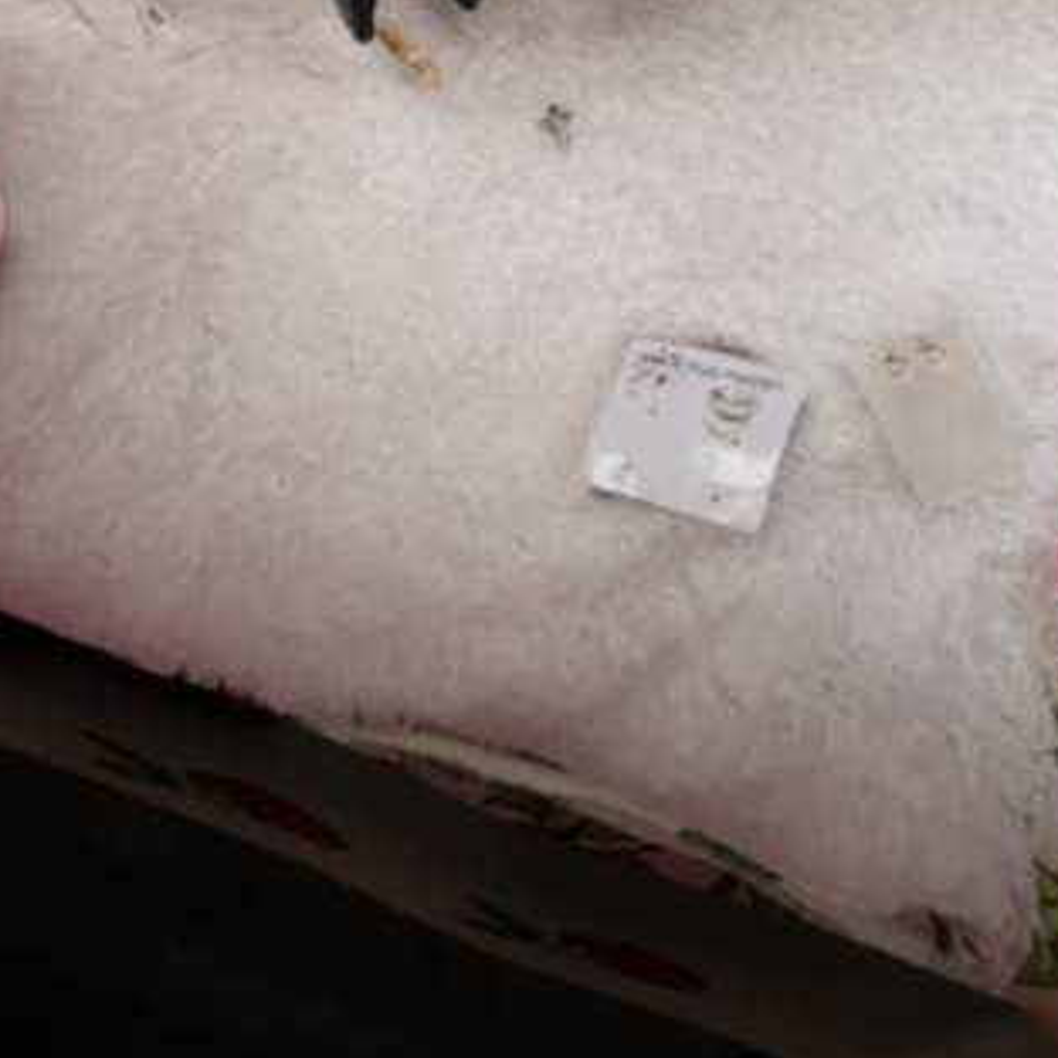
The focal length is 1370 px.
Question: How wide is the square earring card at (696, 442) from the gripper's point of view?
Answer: ~39 millimetres

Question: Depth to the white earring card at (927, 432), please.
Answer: ~295 millimetres

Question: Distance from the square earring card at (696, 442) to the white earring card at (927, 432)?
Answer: ~50 millimetres

